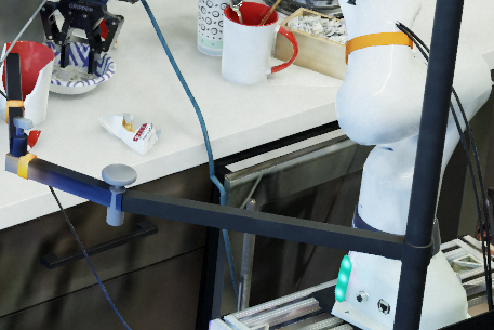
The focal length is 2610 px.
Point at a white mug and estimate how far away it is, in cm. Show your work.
Location: (253, 55)
Opposite edges: (259, 3), (259, 83)
Span in pixels = 83 − 3 = 80 px
Actual span ≈ 13.1 cm
Depth = focal length × actual span / span in pixels = 2610 × 13.1 / 80 = 427.4 cm
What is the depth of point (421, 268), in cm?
325.6
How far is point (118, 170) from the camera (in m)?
3.322
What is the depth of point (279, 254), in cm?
422.4
